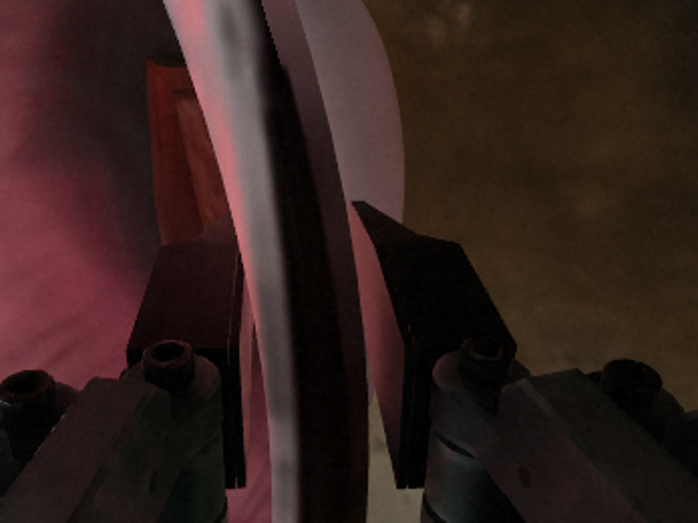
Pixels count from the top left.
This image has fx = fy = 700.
Input: How far apart are the spot at (x=361, y=35) and the spot at (x=176, y=449) in real space, point to point (mm)? Say it as you would aloud.
Output: one hundred fifteen millimetres
Input: So how far is the spot at (x=192, y=278) from the spot at (x=349, y=507) (mm)? Say it as you would aloud.
Output: thirty-nine millimetres
Input: So how far away from us is the spot at (x=5, y=401) in this picture (mm)? Say it as you would aloud.
Output: sixty-two millimetres
Input: Estimate the distance between the camera and the spot at (x=318, y=439). (in mm) Say it as you would aloud.
Output: ninety-five millimetres
